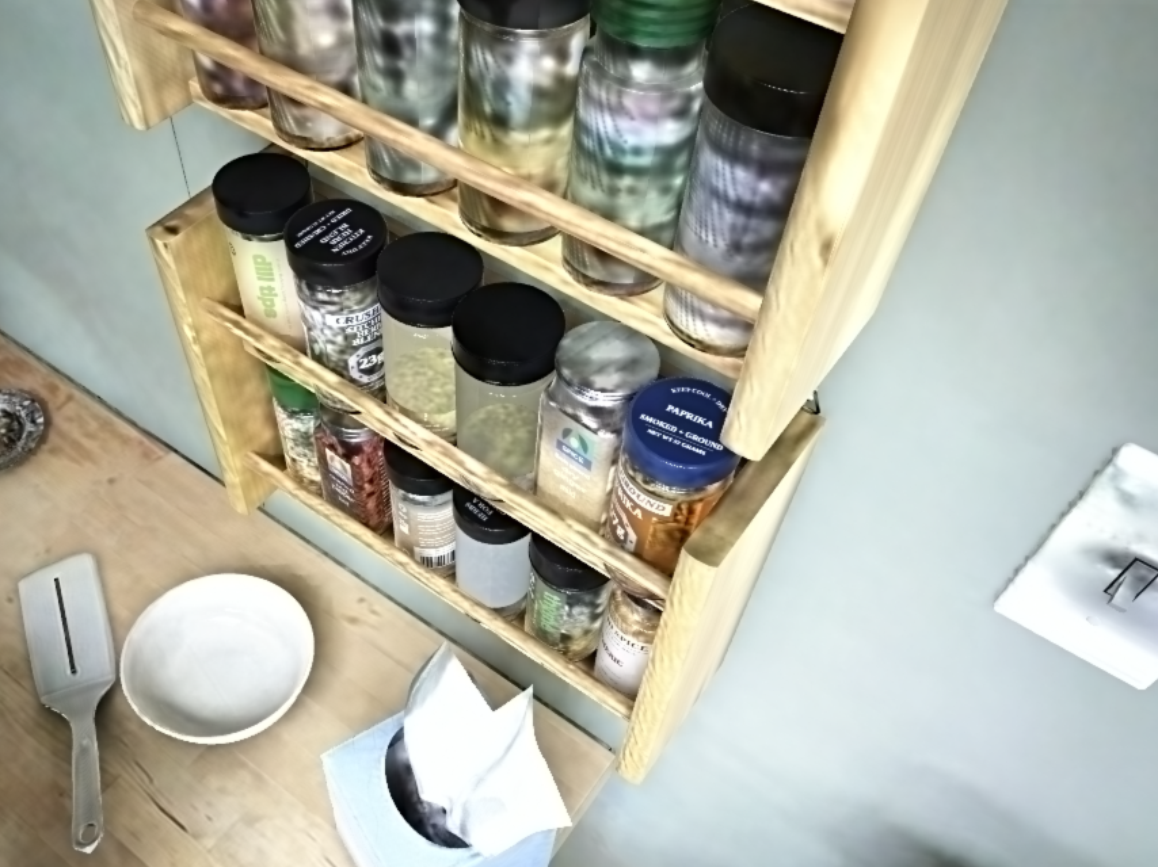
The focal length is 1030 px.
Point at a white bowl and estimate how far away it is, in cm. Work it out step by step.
Position in the image: (195, 687)
Endpoints: (176, 738), (257, 577)
Size in the image = sqrt((257 - 176)**2 + (738 - 577)**2) = 180 px
Real size ~ 13.9 cm
Distance = focal length * real size / size in the image = 1030 * 13.9 / 180 = 79.5 cm
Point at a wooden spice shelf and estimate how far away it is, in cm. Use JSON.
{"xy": [227, 407], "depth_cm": 61.3}
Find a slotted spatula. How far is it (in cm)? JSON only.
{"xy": [86, 592], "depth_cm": 86.9}
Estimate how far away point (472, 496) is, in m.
0.560
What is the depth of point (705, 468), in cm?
40.9
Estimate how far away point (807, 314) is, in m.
0.304
